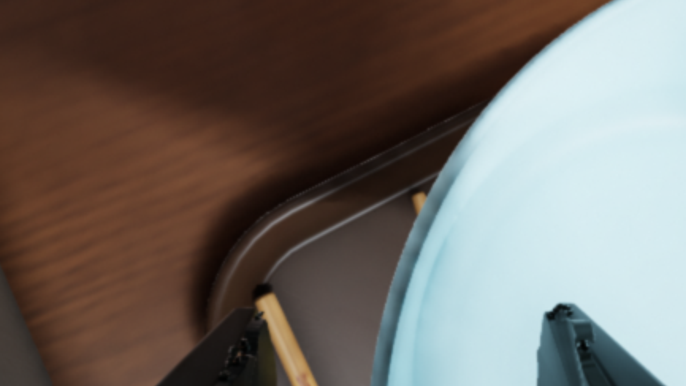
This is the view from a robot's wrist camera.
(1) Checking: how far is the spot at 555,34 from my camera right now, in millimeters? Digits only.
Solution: 287
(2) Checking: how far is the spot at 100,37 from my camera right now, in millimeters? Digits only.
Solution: 270
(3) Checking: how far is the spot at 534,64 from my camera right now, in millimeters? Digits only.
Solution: 85
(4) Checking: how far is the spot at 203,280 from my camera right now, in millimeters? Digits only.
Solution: 266
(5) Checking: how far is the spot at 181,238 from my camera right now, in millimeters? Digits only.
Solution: 266
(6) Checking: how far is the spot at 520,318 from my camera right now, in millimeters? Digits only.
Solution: 130
